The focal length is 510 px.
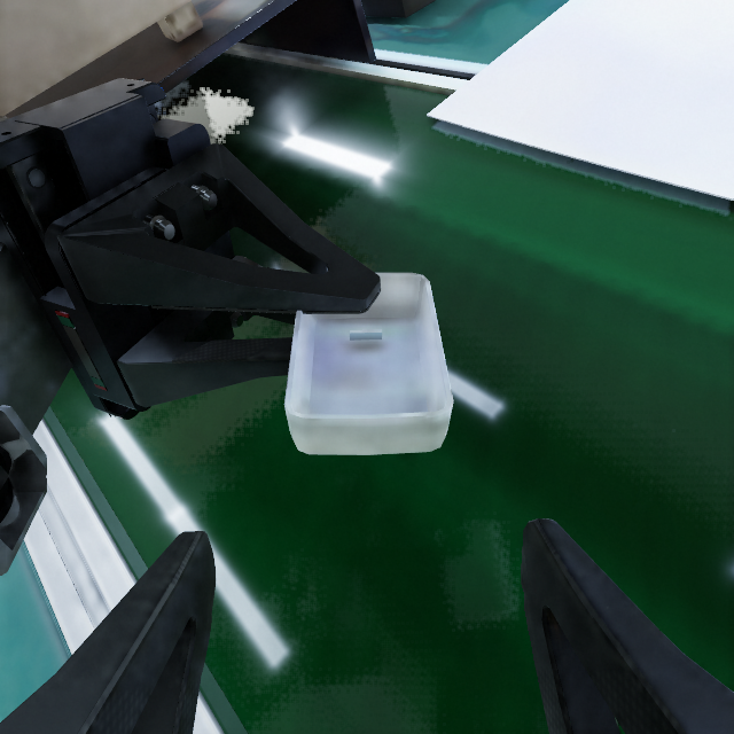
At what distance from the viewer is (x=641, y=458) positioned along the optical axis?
0.220m

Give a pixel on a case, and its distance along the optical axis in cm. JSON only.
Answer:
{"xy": [361, 358], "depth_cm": 15.1}

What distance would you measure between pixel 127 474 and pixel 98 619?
0.080 meters

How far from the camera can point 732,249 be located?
10.46 inches

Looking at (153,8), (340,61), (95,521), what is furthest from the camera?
(340,61)

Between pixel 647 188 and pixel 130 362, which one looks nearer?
pixel 130 362

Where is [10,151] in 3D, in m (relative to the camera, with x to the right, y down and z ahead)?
(-0.088, -0.053, 0.126)

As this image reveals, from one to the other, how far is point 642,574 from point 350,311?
6.11 inches

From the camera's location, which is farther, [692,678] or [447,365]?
[447,365]

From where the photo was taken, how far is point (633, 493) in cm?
21.2

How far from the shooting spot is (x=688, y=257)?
27.1 cm

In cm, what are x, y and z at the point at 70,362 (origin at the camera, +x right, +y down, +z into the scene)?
(-10.2, -0.1, 17.4)

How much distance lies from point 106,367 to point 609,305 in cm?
23.9

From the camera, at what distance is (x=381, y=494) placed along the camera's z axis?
9.66 inches

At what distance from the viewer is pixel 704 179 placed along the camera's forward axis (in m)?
0.289

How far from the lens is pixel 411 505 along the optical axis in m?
0.238

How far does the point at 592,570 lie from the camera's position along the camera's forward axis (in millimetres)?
84

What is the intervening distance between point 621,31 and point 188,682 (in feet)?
1.653
